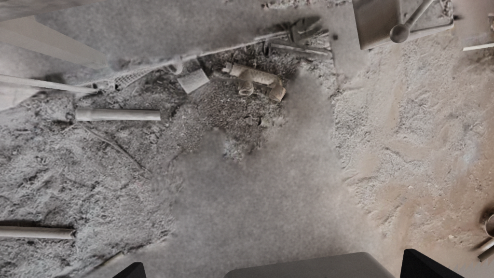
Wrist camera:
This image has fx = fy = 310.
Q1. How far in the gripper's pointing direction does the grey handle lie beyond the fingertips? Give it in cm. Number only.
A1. 32.8

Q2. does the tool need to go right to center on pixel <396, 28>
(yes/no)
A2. Yes

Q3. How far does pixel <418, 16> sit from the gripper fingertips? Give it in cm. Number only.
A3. 40.2

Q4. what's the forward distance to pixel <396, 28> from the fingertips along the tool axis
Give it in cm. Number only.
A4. 33.2

